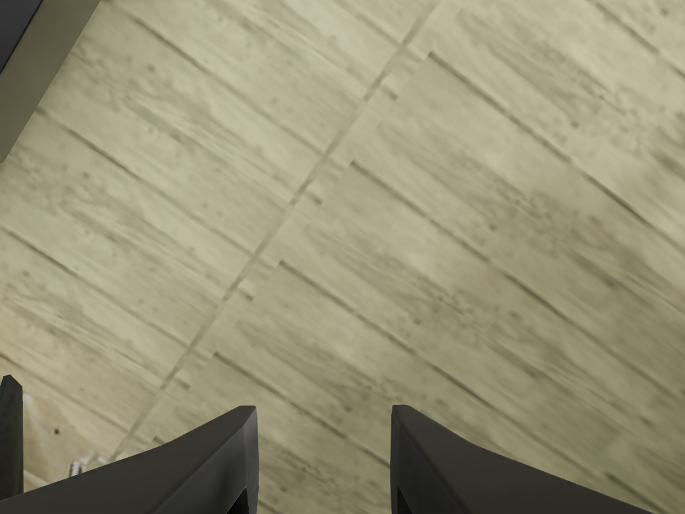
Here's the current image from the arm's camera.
Measured from the camera, the surface at 168,67 is 1.040 meters away.
In camera coordinates, the surface at 134,302 has a depth of 1.148 meters.
Seen from the camera, the surface at 561,260 lies at a depth of 1.124 meters.
The surface at 281,454 is at a depth of 1.229 meters.
The surface at 168,67 lies at a distance from the surface at 561,260 of about 0.589 meters.
The actual distance between the surface at 154,356 and the surface at 294,303 is close to 0.222 meters.
